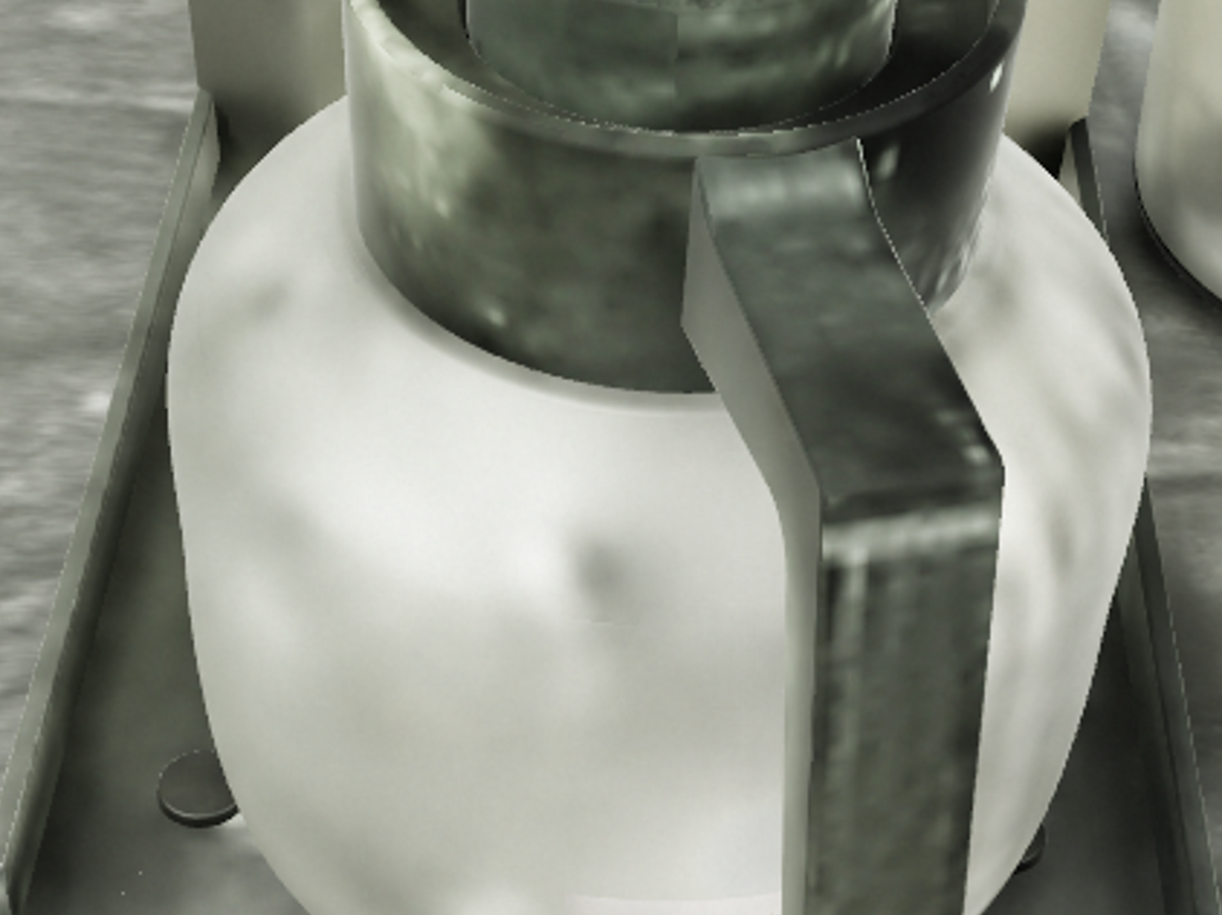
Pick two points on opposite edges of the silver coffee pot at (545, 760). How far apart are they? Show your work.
True size ≈ 15.4 cm
Opposite edges: (188, 273), (1117, 582)
Apparent size = sqrt((1117 - 188)^2 + (582 - 273)^2) = 979 px
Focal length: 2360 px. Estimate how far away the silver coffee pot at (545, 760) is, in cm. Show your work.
Distance = focal length * true size / apparent size = 2360 * 15.4 / 979 = 37.1 cm
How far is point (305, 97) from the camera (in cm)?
54.1
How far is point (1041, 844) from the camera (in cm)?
43.5
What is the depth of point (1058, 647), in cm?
36.4
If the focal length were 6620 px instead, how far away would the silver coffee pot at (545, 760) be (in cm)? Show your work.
Distance = focal length * true size / apparent size = 6620 * 15.4 / 979 = 104.1 cm
